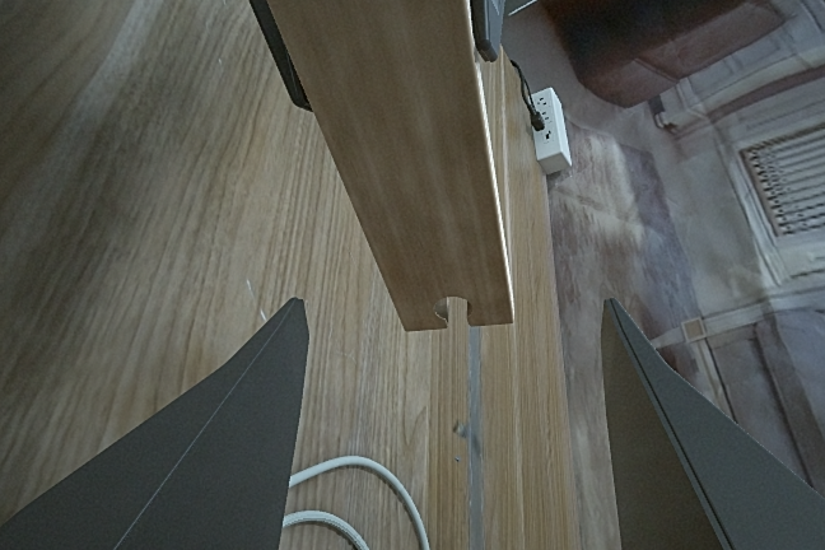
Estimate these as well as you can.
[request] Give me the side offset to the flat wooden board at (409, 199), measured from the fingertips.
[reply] left 13 millimetres
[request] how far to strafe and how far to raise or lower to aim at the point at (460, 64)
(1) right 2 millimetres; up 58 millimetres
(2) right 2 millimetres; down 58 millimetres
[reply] 1
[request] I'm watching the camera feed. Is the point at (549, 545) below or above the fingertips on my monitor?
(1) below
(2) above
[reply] 1
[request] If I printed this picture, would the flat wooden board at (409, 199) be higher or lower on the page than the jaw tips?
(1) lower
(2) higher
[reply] 2
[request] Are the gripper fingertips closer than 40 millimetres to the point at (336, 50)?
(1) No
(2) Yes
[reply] 1
